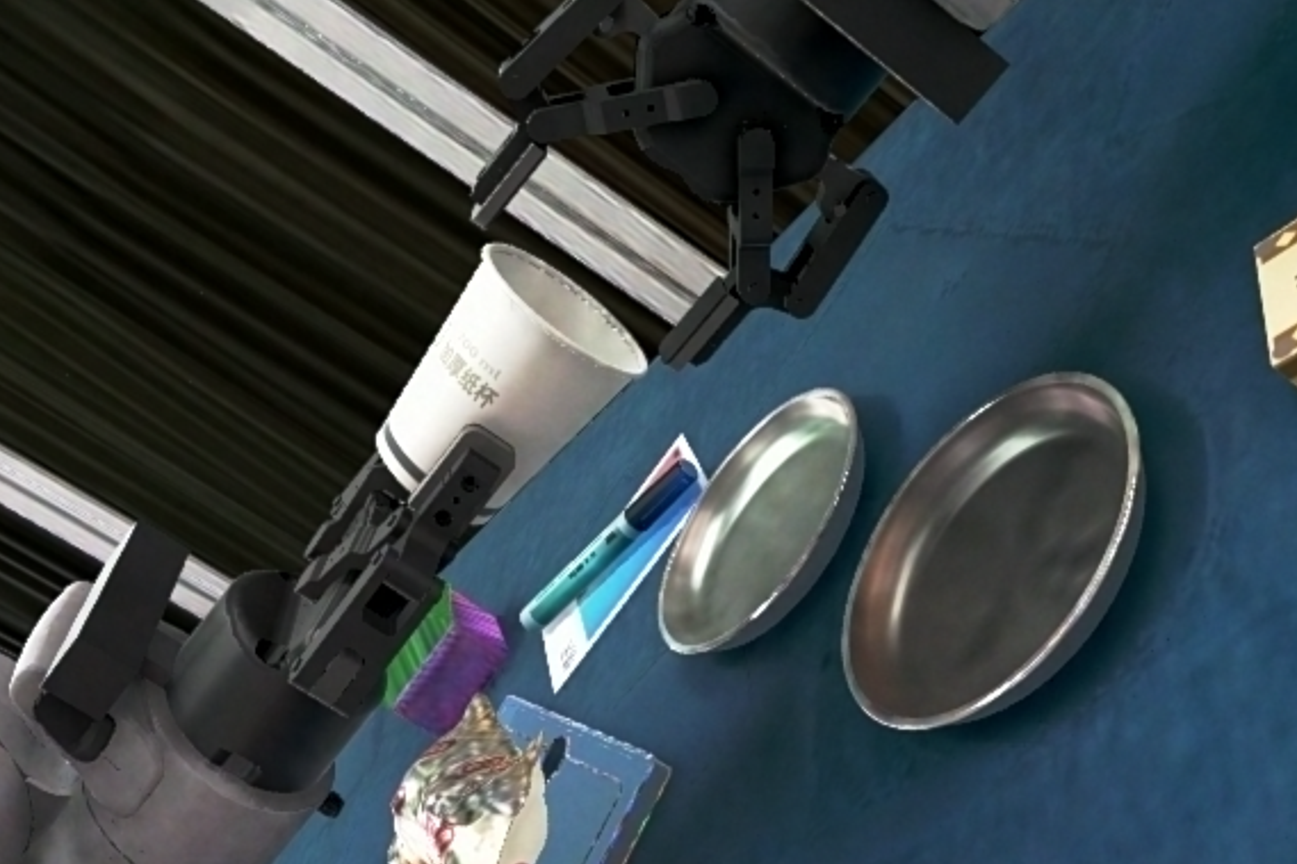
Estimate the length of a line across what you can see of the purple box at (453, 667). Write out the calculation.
Actual span ≈ 8.1 cm
Edges: (418, 727), (486, 613)
Span in the image = sqrt((486 - 418)^2 + (727 - 613)^2) = 133 px
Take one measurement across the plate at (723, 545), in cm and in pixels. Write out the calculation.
Actual span ≈ 13.3 cm
Edges: (681, 652), (850, 399)
Span in the image = sqrt((850 - 681)^2 + (652 - 399)^2) = 304 px
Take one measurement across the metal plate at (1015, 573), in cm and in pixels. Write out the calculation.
Actual span ≈ 13.3 cm
Edges: (886, 724), (1112, 385)
Span in the image = sqrt((1112 - 886)^2 + (724 - 385)^2) = 407 px
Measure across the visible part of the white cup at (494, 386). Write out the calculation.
Actual span ≈ 6.2 cm
Edges: (428, 348), (576, 433)
Span in the image = sqrt((576 - 428)^2 + (433 - 348)^2) = 171 px
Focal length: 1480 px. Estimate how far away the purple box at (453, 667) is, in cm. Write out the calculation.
Depth = focal length * actual span / span in the image = 1480 * 8.1 / 133 = 90.1 cm
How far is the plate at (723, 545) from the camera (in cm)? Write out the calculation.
Depth = focal length * actual span / span in the image = 1480 * 13.3 / 304 = 64.8 cm
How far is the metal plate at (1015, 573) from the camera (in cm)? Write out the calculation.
Depth = focal length * actual span / span in the image = 1480 * 13.3 / 407 = 48.4 cm
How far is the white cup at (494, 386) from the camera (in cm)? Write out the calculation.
Depth = focal length * actual span / span in the image = 1480 * 6.2 / 171 = 53.7 cm
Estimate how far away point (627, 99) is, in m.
0.530
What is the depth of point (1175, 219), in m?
0.552
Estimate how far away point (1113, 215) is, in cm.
59.3
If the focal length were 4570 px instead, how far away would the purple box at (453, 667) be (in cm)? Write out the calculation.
Depth = focal length * actual span / span in the image = 4570 * 8.1 / 133 = 278.3 cm
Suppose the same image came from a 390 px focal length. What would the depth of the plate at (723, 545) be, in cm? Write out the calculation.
Depth = focal length * actual span / span in the image = 390 * 13.3 / 304 = 17.1 cm
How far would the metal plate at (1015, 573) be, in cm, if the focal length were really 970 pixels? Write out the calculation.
Depth = focal length * actual span / span in the image = 970 * 13.3 / 407 = 31.7 cm
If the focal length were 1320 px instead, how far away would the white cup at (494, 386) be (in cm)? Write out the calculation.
Depth = focal length * actual span / span in the image = 1320 * 6.2 / 171 = 47.9 cm
